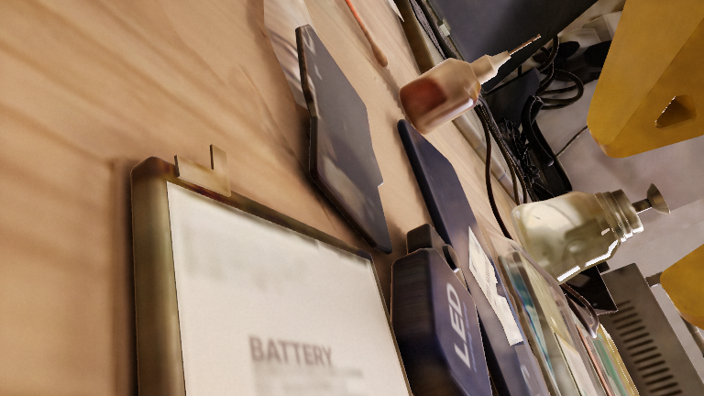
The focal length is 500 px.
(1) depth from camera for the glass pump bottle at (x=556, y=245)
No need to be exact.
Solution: 15 inches
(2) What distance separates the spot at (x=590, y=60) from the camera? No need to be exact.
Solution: 26 inches
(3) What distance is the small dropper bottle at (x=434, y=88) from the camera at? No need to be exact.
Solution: 9 inches
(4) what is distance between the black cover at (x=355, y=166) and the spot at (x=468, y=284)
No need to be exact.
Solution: 3 inches
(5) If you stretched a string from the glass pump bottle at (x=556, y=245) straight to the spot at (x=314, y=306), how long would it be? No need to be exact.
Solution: 13 inches
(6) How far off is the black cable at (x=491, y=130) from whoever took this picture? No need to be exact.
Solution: 18 inches
